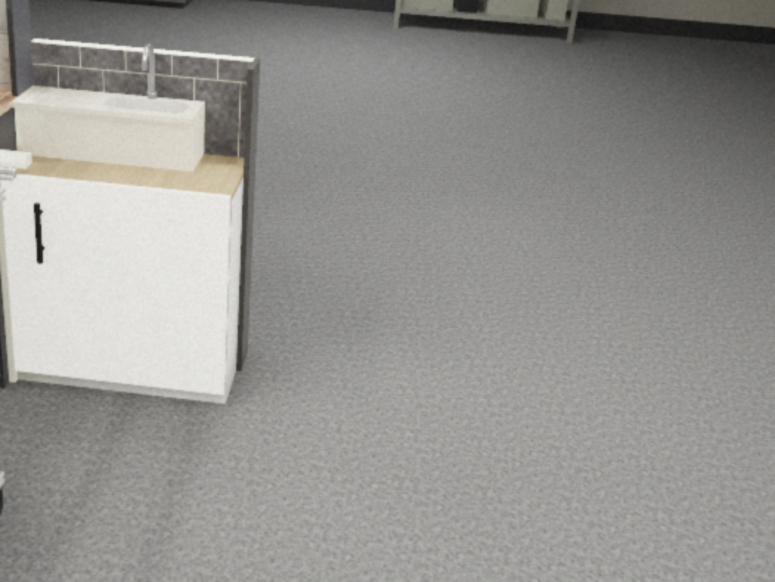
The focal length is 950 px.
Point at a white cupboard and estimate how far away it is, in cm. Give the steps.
Pixel: (158, 293)
Edge pixels: (7, 273), (227, 295)
Size in the image = sqrt((227 - 7)**2 + (295 - 273)**2) = 221 px
Physical size ~ 45.7 cm
Depth = focal length * physical size / size in the image = 950 * 45.7 / 221 = 196.4 cm
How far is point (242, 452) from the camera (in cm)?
189.5
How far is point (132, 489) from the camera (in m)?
1.776
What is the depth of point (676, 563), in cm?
168.5
